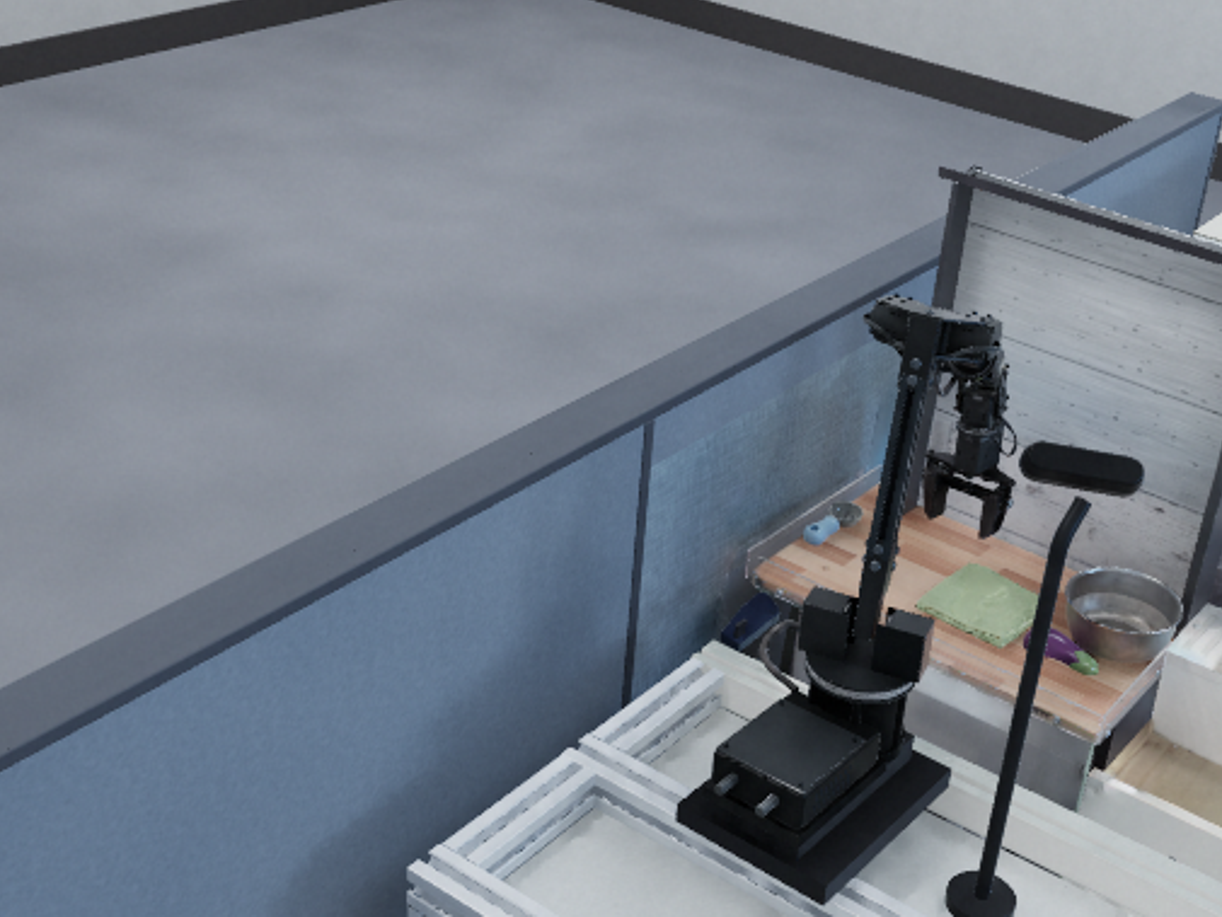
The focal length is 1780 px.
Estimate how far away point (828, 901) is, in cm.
142.5
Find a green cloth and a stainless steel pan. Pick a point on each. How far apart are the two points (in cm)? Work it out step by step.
Green cloth: pixel (986, 615), depth ≈ 178.3 cm
Stainless steel pan: pixel (1128, 598), depth ≈ 181.5 cm
Offset in the image plane ≈ 15.2 cm
Depth offset = 181.5 - 178.3 = 3.2 cm
Total distance = √(offset in the image plane² + depth offset²) = √(15.2² + 3.2²) = 15.5 cm
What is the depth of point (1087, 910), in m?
1.50
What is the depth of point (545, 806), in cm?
149.6
